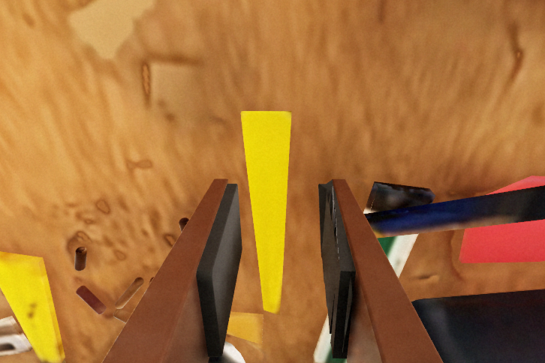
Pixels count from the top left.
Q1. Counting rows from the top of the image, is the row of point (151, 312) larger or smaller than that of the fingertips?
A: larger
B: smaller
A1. A

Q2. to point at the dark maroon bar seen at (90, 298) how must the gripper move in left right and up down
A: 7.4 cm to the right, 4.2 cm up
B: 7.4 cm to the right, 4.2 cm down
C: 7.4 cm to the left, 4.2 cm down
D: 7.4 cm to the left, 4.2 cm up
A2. C

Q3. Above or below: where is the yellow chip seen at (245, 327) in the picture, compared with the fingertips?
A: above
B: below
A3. B

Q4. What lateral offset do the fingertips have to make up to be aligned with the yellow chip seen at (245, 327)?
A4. 1.5 cm to the left

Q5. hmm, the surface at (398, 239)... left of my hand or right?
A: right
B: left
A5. A

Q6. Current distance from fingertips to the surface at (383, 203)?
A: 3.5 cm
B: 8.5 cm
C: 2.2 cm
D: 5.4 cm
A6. A

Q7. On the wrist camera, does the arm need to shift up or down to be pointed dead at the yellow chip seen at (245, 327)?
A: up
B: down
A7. B

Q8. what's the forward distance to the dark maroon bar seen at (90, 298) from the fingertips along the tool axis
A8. 0.7 cm

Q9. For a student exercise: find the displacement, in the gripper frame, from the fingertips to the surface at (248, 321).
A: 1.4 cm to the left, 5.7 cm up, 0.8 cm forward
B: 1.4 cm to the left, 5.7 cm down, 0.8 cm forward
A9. B

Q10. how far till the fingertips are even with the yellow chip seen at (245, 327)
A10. 0.8 cm

